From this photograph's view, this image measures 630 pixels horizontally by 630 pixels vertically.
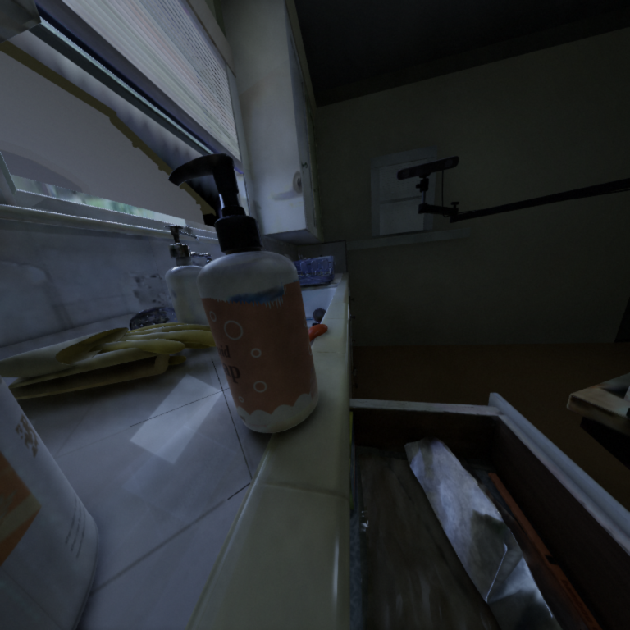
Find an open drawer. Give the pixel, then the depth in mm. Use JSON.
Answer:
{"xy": [529, 467], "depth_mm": 219}

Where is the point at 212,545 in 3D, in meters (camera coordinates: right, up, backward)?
(-0.045, -0.102, -0.083)

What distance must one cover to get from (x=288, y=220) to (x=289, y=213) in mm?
39

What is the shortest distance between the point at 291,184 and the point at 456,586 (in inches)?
57.27

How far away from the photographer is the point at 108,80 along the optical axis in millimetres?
555

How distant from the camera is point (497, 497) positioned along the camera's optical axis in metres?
0.244

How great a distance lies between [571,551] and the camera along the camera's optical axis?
0.179 m

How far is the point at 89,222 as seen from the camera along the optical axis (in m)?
0.419

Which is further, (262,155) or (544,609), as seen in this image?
(262,155)

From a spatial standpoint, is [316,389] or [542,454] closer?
[316,389]

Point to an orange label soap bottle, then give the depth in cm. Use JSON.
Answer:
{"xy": [276, 380], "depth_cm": 11.9}

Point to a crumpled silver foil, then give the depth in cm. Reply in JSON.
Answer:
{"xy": [449, 489], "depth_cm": 23.7}

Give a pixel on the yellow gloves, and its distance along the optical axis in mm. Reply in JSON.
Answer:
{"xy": [124, 356], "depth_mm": 199}

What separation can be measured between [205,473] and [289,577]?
0.232 feet

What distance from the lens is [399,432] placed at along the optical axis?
304 millimetres

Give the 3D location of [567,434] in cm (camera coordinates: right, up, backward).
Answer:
(137.9, -65.2, -102.5)

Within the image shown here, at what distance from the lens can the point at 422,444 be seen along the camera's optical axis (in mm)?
290

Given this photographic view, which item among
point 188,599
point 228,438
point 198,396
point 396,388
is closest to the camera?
point 188,599

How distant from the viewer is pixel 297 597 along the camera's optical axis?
6.7 centimetres

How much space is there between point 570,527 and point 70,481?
0.412 m

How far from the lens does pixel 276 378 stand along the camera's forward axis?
119 mm
